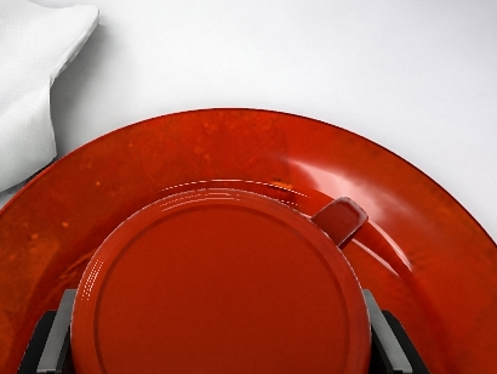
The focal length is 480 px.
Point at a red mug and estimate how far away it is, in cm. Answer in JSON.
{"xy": [217, 306], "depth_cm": 12.8}
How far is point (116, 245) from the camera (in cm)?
13.2
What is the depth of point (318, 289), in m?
0.129
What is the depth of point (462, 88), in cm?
27.8
